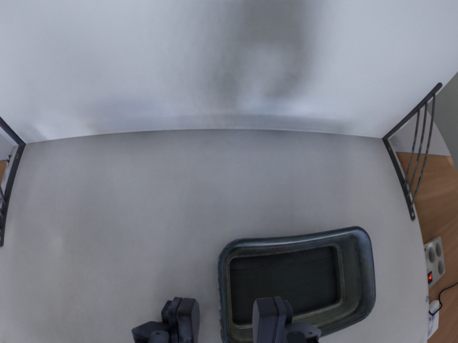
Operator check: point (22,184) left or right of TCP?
Left, as far as I can tell.
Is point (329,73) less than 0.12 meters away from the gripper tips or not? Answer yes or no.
No.
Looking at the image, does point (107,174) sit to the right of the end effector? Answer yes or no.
No.
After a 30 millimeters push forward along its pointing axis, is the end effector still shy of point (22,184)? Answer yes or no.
Yes.
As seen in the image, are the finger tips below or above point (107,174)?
The finger tips appear below point (107,174) in the image.
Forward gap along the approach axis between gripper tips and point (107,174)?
10.4 centimeters ahead.
